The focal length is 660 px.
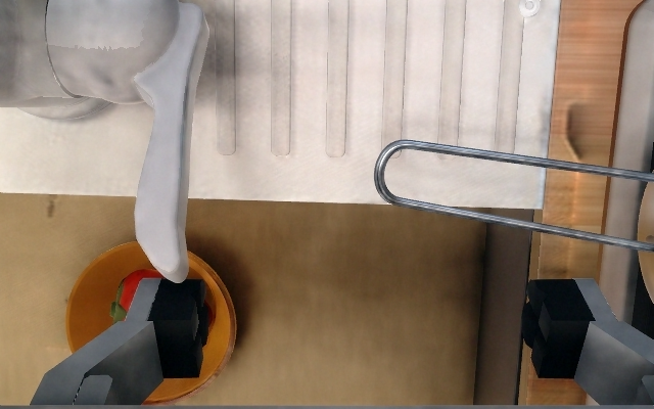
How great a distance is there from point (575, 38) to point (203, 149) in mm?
124

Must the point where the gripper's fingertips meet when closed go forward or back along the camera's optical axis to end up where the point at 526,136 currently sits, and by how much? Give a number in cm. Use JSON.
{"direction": "forward", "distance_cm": 5.0}

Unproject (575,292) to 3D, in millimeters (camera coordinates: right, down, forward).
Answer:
(57, 20, 152)

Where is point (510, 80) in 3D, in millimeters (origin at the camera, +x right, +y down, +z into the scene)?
(58, -39, 211)

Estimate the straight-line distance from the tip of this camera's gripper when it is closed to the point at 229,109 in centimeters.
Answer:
8.6

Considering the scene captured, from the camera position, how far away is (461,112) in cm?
21.4

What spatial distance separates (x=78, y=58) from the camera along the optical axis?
0.159m

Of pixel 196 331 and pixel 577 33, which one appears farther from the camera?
pixel 577 33

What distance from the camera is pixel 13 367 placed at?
1.126 feet

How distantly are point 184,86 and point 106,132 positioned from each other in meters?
0.073

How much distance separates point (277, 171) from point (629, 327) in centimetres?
12.0

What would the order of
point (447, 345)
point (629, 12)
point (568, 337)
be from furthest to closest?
point (447, 345)
point (629, 12)
point (568, 337)

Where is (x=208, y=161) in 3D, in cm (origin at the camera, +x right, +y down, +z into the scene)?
(-3.9, -1.5, 22.2)

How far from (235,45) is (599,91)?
0.117 metres

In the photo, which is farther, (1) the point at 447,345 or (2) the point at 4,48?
(1) the point at 447,345

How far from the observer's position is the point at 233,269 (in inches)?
12.92

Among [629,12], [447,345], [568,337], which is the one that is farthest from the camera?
[447,345]

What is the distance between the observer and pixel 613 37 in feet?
0.680

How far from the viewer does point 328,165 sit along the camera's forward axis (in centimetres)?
22.0

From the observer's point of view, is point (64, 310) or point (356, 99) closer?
point (356, 99)

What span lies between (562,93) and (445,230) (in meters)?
0.116

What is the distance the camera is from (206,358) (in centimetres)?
32.1

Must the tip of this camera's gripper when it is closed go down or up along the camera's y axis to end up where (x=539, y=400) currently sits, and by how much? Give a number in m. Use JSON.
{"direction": "down", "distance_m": 0.046}

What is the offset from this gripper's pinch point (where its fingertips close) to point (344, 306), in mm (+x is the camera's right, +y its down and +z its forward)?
(-1, 27, 162)

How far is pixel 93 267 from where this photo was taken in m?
0.305

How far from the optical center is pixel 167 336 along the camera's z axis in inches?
5.77
